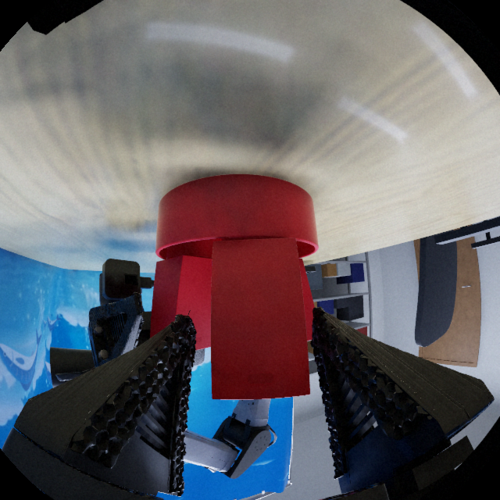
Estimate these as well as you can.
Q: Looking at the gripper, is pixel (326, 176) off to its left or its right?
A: Right.
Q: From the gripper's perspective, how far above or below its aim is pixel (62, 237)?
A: 0.012 m up.
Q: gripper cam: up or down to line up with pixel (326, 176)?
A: Up.
